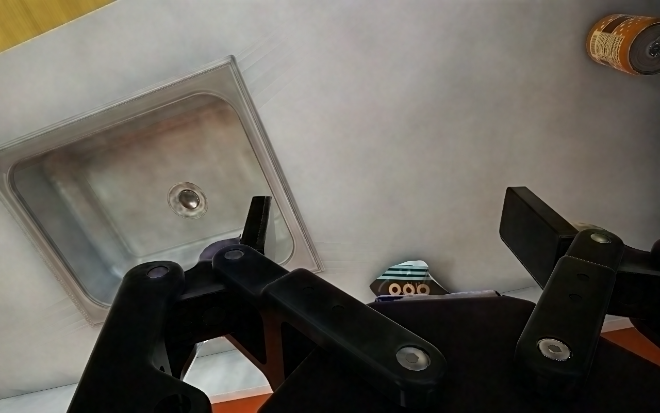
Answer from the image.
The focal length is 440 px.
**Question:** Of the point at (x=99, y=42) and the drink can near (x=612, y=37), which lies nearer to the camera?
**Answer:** The drink can near (x=612, y=37)

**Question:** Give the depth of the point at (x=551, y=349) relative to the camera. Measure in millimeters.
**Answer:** 77 millimeters

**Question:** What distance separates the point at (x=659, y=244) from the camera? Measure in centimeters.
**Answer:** 11.6 centimeters

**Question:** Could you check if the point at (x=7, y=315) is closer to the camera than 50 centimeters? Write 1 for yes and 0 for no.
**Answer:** 0

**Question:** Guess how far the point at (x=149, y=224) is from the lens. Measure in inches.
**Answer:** 33.9 inches

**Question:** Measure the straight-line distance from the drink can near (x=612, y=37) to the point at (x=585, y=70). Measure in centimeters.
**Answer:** 8.1 centimeters

